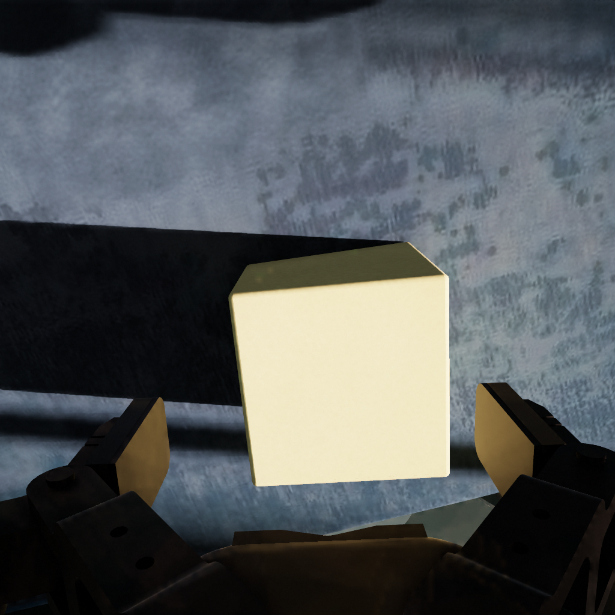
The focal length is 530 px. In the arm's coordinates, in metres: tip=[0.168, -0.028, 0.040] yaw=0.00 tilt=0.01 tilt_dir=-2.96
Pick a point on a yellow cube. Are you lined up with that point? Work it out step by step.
Yellow cube: pixel (379, 411)
Spot straight below the gripper: (318, 380)
Error right in the picture ≈ 0.020 m
Error up in the picture ≈ -0.012 m
Picture right, in the arm's axes = (cos(yaw), sin(yaw)) = (cos(0.00), sin(0.00)) = (1.000, 0.000)
Picture up, in the arm's axes = (-sin(yaw), cos(yaw)) = (0.000, 1.000)
Move = error right * picture right + error up * picture up = 0.020 * (1.000, 0.000) + (-0.012) * (0.000, 1.000) = (0.020, -0.012) m
Goal = tip + move = (0.168, -0.028) + (0.020, -0.012) = (0.188, -0.040) m
Length of the move = sqrt(0.020^2 + (-0.012)^2) = 0.023 m
Lined up (within 0.02 m)? 0.023 >= 0.02, so no
